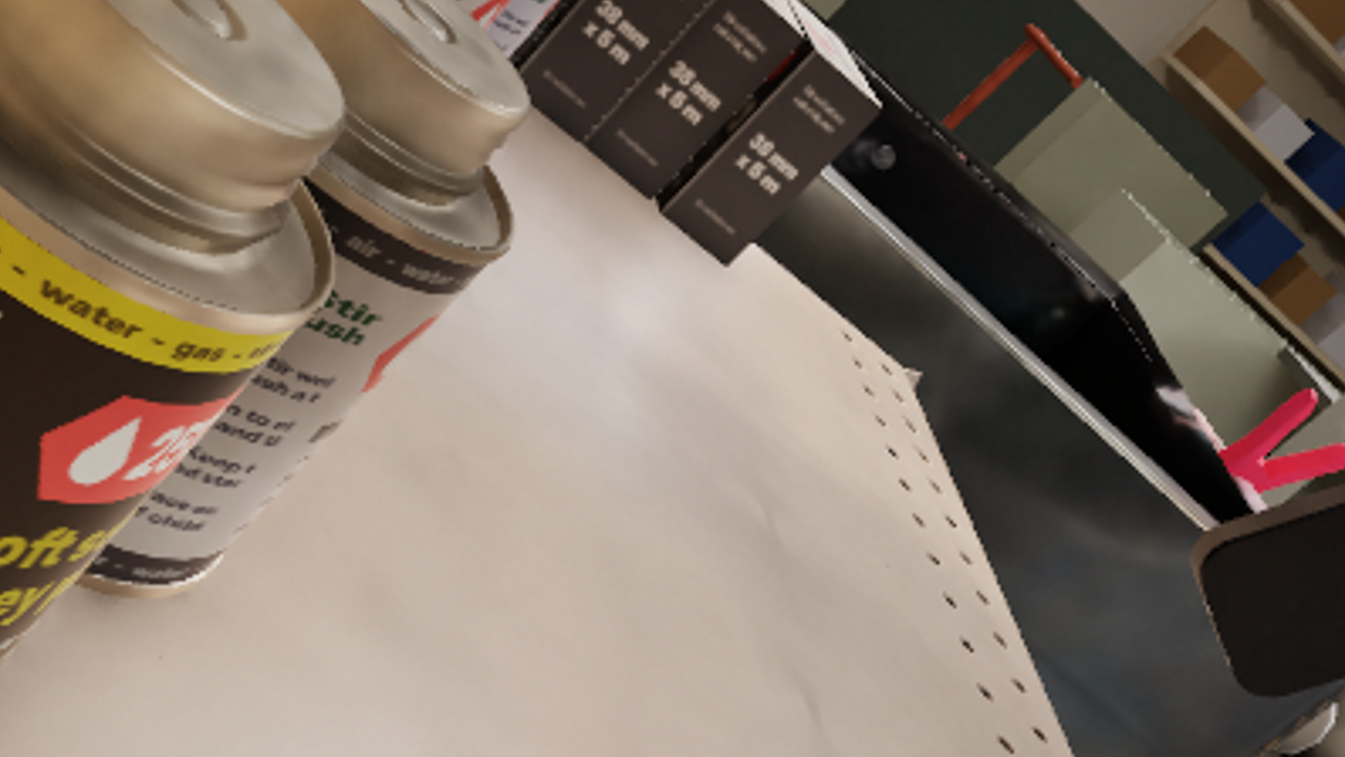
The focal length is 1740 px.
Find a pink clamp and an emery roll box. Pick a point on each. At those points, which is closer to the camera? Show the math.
Pink clamp: at (1272, 427), depth ≈ 108.9 cm
Emery roll box: at (819, 69), depth ≈ 66.7 cm
Comparison: 66.7 < 108.9
Closer: emery roll box
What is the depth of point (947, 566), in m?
0.62
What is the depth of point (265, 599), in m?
0.30
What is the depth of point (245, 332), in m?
0.19
